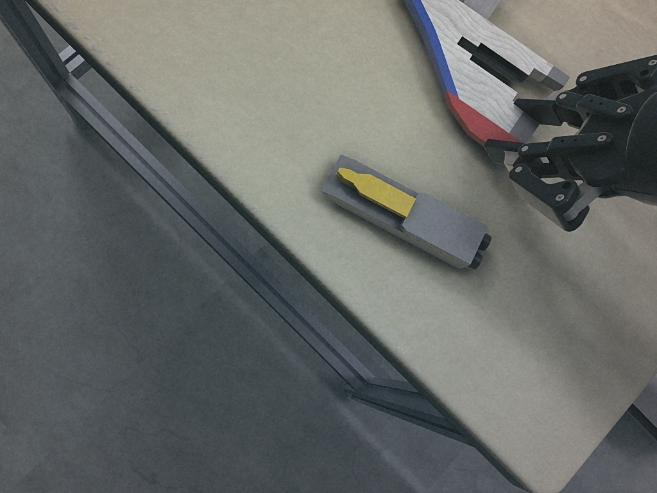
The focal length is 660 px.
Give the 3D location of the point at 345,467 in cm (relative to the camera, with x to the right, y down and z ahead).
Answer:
(3.5, 45.0, 134.8)

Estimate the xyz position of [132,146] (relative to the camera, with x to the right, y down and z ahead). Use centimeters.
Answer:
(-34.6, -17.6, 116.5)

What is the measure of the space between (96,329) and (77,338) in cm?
4.1

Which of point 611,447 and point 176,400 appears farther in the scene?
point 611,447

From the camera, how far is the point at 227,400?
1342 millimetres

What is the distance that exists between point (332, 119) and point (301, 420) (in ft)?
3.12

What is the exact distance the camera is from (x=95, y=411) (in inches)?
51.54

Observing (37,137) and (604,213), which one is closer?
(604,213)

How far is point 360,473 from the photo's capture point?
1.35 metres

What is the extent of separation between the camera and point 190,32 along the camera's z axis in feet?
1.70

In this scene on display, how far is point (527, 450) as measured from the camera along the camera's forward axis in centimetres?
49.3

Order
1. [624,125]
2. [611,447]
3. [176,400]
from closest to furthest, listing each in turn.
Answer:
1. [624,125]
2. [176,400]
3. [611,447]

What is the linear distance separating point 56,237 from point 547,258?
43.74 inches

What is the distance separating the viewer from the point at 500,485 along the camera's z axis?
1.38 m

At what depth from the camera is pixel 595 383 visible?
50.8 centimetres

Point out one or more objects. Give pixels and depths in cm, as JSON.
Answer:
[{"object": "engine", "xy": [456, 241], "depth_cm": 48.7}, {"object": "wing", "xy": [487, 115], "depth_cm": 51.4}]

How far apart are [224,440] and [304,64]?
3.231 feet

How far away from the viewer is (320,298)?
55.12 inches
